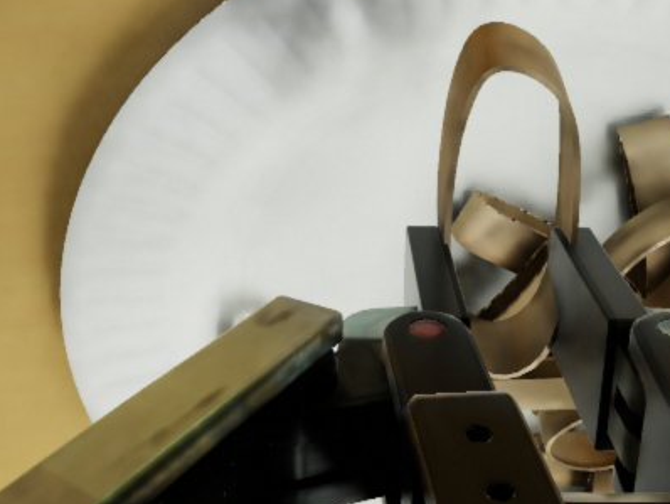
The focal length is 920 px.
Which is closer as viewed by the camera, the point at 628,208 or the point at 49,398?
the point at 628,208

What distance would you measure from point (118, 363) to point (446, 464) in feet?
0.542

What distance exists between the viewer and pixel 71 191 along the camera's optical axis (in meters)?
0.230

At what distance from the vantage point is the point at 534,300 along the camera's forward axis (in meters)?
0.172

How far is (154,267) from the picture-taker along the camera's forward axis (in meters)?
0.228

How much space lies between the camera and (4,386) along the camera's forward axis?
0.268 m

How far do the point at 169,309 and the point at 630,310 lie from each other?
13.2cm

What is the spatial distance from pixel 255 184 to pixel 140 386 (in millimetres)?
65

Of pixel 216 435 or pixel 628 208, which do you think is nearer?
pixel 216 435

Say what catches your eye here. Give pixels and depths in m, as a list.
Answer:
- rubber band (497,44): 0.140 m

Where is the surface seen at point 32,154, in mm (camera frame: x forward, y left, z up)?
(224, 73, 24)

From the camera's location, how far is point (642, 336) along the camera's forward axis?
0.123 metres

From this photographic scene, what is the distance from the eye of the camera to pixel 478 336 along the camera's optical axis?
6.83 inches

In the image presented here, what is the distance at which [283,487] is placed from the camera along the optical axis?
0.121m

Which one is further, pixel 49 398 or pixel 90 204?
pixel 49 398

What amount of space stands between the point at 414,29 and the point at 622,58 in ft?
0.168

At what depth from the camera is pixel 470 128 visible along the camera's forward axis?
8.64 inches

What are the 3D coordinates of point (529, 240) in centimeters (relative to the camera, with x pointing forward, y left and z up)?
(22.6, -4.8, 0.3)
